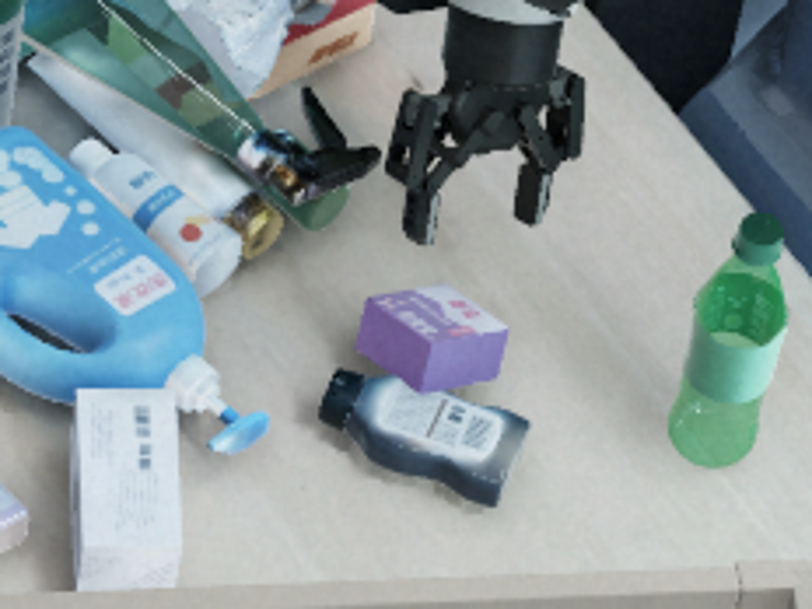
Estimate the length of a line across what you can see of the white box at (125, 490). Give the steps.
Physical size ≈ 6.9 cm
Edge pixels: (70, 490), (178, 490)
Size in pixels = 178 − 70 = 108 px
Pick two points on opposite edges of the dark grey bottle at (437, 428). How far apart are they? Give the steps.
Physical size ≈ 5.9 cm
Edge pixels: (421, 479), (450, 392)
Size in pixels = √((450 − 421)² + (479 − 392)²) = 92 px
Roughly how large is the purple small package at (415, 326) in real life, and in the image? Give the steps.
Physical size ≈ 9.6 cm
Edge pixels: (373, 297), (493, 380)
Size in pixels = √((493 − 373)² + (380 − 297)²) = 146 px
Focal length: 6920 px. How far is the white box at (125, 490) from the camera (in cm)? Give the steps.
Depth = focal length × physical size / size in pixels = 6920 × 6.9 / 108 = 442.1 cm
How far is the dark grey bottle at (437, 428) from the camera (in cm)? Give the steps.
Depth = focal length × physical size / size in pixels = 6920 × 5.9 / 92 = 443.8 cm
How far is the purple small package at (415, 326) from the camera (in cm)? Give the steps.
Depth = focal length × physical size / size in pixels = 6920 × 9.6 / 146 = 455.0 cm
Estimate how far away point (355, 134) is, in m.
4.674
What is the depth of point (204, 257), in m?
4.525
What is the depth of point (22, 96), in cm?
465.7
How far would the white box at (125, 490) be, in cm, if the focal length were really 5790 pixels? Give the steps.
Depth = focal length × physical size / size in pixels = 5790 × 6.9 / 108 = 369.9 cm
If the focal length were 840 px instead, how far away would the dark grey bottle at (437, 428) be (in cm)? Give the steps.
Depth = focal length × physical size / size in pixels = 840 × 5.9 / 92 = 53.9 cm
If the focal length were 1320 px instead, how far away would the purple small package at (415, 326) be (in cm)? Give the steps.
Depth = focal length × physical size / size in pixels = 1320 × 9.6 / 146 = 86.8 cm
